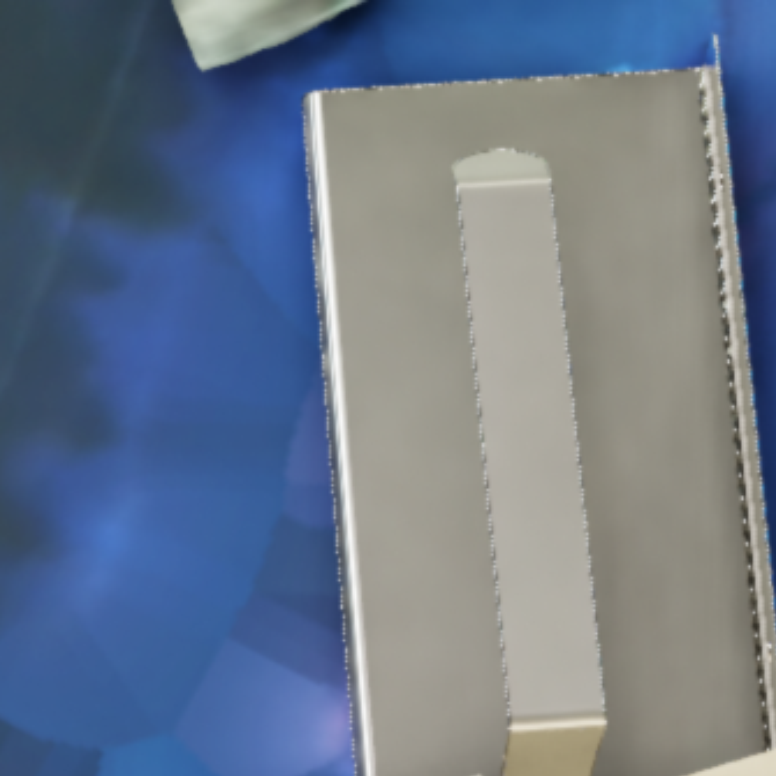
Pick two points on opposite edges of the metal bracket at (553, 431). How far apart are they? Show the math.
Actual size ≈ 9.6 cm
Endpoints: (329, 454), (754, 411)
Size in the image = √((754 − 329)² + (454 − 411)²) = 427 px
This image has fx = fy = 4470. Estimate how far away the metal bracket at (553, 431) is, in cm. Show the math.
Distance from the camera = focal length × actual size ÷ size in the image = 4470 × 9.6 ÷ 427 = 100.5 cm
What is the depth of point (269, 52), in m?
1.035
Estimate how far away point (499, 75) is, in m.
1.033
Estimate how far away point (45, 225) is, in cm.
102.5
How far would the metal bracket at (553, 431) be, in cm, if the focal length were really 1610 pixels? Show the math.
Distance from the camera = focal length × actual size ÷ size in the image = 1610 × 9.6 ÷ 427 = 36.2 cm
